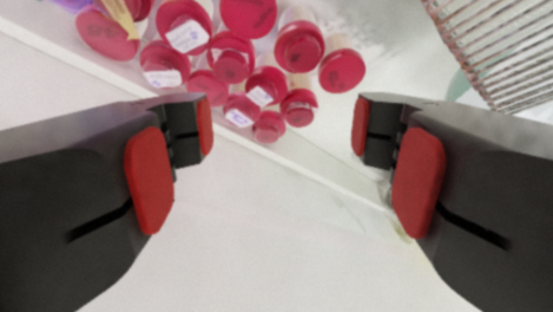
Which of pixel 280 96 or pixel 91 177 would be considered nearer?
pixel 91 177

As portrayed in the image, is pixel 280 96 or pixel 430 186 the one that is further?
pixel 280 96

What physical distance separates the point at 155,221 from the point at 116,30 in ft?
0.79

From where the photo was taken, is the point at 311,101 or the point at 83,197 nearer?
the point at 83,197

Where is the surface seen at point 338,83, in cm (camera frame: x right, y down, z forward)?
(7.7, -9.0, 27.6)

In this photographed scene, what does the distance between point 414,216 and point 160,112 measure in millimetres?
110

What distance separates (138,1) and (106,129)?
0.638 ft

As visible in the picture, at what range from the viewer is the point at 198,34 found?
0.21m

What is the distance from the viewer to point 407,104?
0.10 meters

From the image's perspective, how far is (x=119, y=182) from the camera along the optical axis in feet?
0.20

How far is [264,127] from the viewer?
1.092 ft

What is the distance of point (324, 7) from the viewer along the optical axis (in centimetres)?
25.6

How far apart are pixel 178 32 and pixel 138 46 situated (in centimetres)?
7.1

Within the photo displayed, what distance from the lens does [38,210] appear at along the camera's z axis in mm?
47

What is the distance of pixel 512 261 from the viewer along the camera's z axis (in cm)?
5.0

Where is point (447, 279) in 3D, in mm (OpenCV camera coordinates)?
(47, 34, 63)

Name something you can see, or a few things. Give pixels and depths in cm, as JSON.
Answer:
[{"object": "small red cylinder", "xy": [302, 116], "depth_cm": 30.1}, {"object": "metal wire rack", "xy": [449, 31], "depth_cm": 13.4}]

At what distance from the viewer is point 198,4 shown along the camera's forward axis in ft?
0.70
